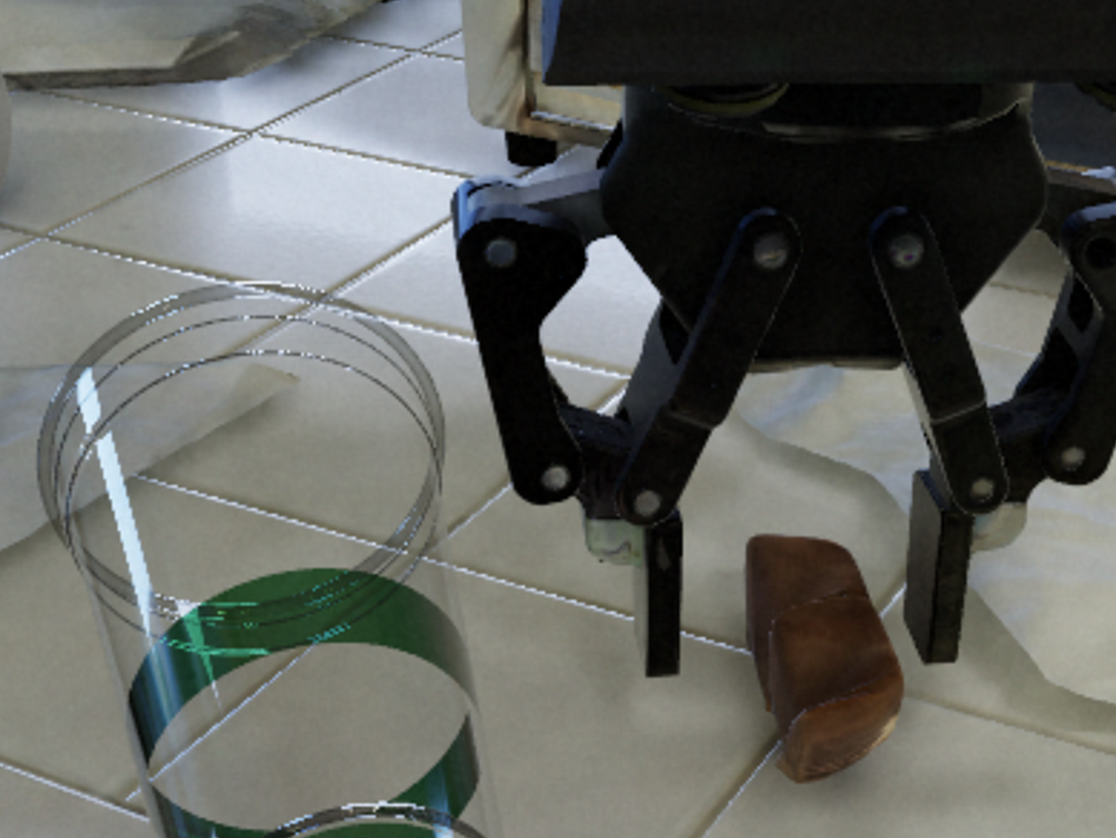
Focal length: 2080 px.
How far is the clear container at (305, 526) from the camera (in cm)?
38.3
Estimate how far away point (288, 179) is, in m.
0.73
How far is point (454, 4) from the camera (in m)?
0.91
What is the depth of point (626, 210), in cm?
37.8
